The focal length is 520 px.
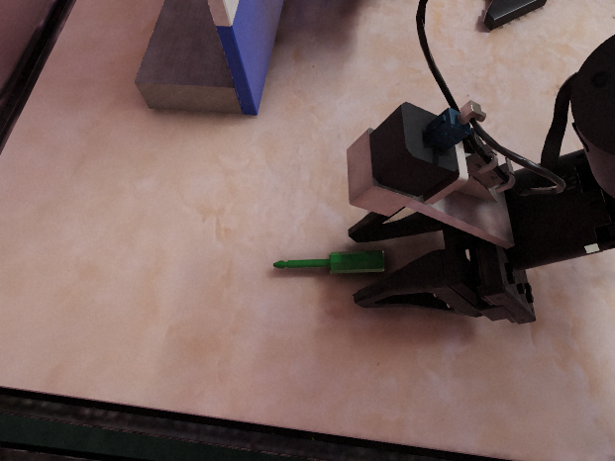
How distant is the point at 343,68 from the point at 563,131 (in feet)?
0.79

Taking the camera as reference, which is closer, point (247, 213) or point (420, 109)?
point (420, 109)

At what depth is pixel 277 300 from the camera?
363 millimetres

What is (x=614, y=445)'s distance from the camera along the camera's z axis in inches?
11.83

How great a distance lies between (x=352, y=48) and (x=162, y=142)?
0.610 feet

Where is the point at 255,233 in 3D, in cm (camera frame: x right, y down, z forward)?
(-3.9, 0.3, 38.8)

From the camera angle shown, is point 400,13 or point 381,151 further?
point 400,13

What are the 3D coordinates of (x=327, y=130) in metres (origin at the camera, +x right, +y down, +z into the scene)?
(0.017, -0.083, 0.425)

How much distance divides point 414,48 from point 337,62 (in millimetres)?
70

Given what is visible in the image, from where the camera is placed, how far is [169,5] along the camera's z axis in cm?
45.8

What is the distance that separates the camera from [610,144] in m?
0.18

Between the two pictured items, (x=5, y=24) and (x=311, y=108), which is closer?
(x=311, y=108)

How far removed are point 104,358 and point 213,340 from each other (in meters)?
0.07

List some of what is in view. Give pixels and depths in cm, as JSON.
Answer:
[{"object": "green toy", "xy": [371, 265], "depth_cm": 35.4}, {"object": "long grey block", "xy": [201, 44], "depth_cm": 43.3}]

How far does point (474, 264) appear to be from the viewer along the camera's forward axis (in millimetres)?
290

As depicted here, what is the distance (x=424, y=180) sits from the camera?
0.23 metres

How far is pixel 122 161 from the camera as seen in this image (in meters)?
0.43

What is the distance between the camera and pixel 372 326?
348 millimetres
